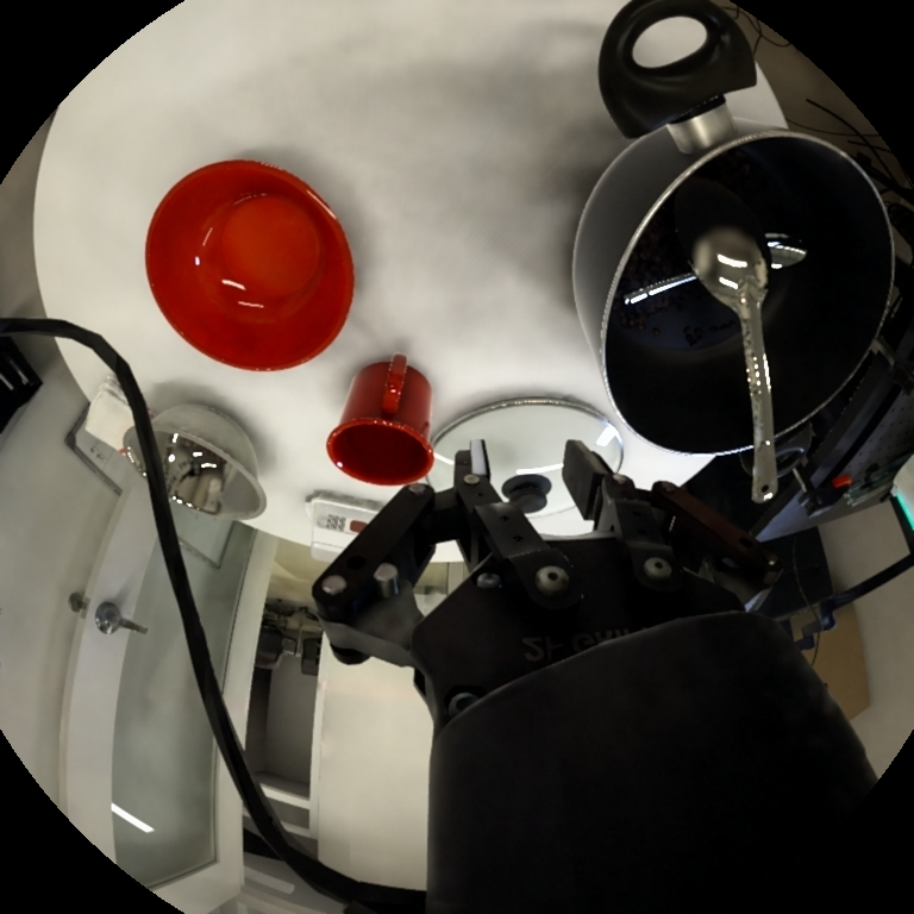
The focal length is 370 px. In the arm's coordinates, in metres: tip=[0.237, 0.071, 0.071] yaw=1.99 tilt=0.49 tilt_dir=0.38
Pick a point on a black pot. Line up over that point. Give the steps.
Black pot: at (655, 402)
Spot straight below the gripper: (500, 295)
Offset right in the image ≈ 0.133 m
Offset up in the image ≈ -0.055 m
Image right, in the arm's axes = (cos(yaw), sin(yaw)) = (cos(1.99), sin(1.99)) = (-0.407, 0.913)
Image up, in the arm's axes = (-sin(yaw), cos(yaw)) = (-0.913, -0.407)
Move = offset right × image right + offset up × image up = 0.133 × (-0.407, 0.913) + (-0.055) × (-0.913, -0.407) = (-0.004, 0.144) m
Goal = tip + move = (0.237, 0.071) + (-0.004, 0.144) = (0.233, 0.215) m
Length of the move = √((-0.004)² + 0.144²) = 0.144 m
Lined up to begin with (within 0.02 m)? 0.144 ≥ 0.02, so no
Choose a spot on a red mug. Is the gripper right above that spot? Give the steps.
Red mug: at (370, 417)
Spot straight below the gripper: (500, 295)
Offset right in the image ≈ -0.099 m
Offset up in the image ≈ -0.064 m
Image right, in the arm's axes = (cos(yaw), sin(yaw)) = (cos(1.99), sin(1.99)) = (-0.407, 0.913)
Image up, in the arm's axes = (-sin(yaw), cos(yaw)) = (-0.913, -0.407)
Move = offset right × image right + offset up × image up = -0.099 × (-0.407, 0.913) + (-0.064) × (-0.913, -0.407) = (0.099, -0.064) m
Goal = tip + move = (0.237, 0.071) + (0.099, -0.064) = (0.336, 0.007) m
Length of the move = √(0.099² + (-0.064)²) = 0.118 m
Lined up (within 0.02 m)? 0.118 ≥ 0.02, so no
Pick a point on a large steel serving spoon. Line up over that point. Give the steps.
Large steel serving spoon: at (728, 236)
Spot straight below the gripper: (500, 295)
Offset right in the image ≈ 0.137 m
Offset up in the image ≈ 0.097 m
Image right, in the arm's axes = (cos(yaw), sin(yaw)) = (cos(1.99), sin(1.99)) = (-0.407, 0.913)
Image up, in the arm's axes = (-sin(yaw), cos(yaw)) = (-0.913, -0.407)
Move = offset right × image right + offset up × image up = 0.137 × (-0.407, 0.913) + 0.097 × (-0.913, -0.407) = (-0.144, 0.086) m
Goal = tip + move = (0.237, 0.071) + (-0.144, 0.086) = (0.093, 0.157) m
Length of the move = √((-0.144)² + 0.086²) = 0.168 m
Lined up to begin with (within 0.02 m)? 0.168 ≥ 0.02, so no
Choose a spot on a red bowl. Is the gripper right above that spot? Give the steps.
Red bowl: at (251, 296)
Spot straight below the gripper: (500, 295)
Offset right in the image ≈ -0.205 m
Offset up in the image ≈ 0.014 m
Image right, in the arm's axes = (cos(yaw), sin(yaw)) = (cos(1.99), sin(1.99)) = (-0.407, 0.913)
Image up, in the arm's axes = (-sin(yaw), cos(yaw)) = (-0.913, -0.407)
Move = offset right × image right + offset up × image up = -0.205 × (-0.407, 0.913) + 0.014 × (-0.913, -0.407) = (0.071, -0.193) m
Goal = tip + move = (0.237, 0.071) + (0.071, -0.193) = (0.308, -0.122) m
Length of the move = √(0.071² + (-0.193)²) = 0.206 m
Lined up (within 0.02 m)? 0.206 ≥ 0.02, so no
